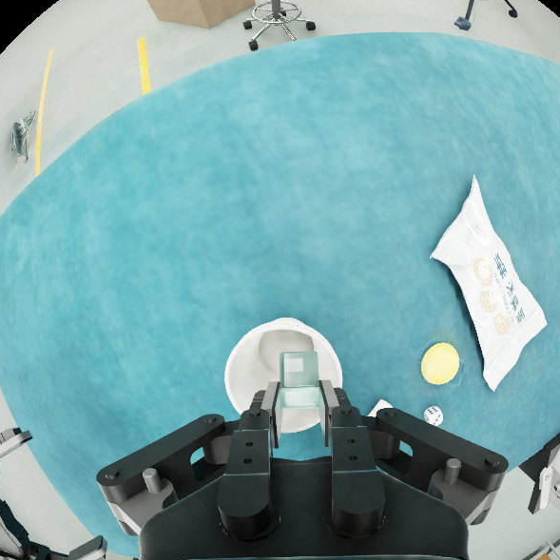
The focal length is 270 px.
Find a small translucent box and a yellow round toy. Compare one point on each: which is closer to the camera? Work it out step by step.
Small translucent box: pixel (297, 389), depth: about 14.5 cm
Yellow round toy: pixel (446, 367), depth: about 25.3 cm
Comparison: 14.5 < 25.3
Answer: small translucent box
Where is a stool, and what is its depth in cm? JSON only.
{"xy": [277, 15], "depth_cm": 65.4}
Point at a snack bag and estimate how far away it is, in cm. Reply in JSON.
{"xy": [499, 339], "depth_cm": 24.8}
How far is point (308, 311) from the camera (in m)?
0.263
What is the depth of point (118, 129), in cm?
22.5
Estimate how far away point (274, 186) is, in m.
0.244
